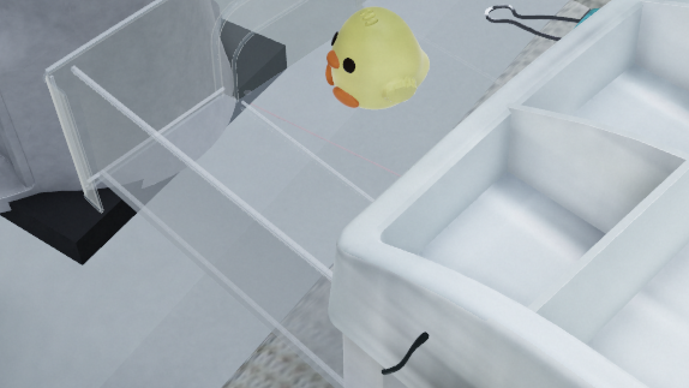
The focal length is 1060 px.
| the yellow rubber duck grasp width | 3.6 cm |
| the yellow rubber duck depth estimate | 37.0 cm |
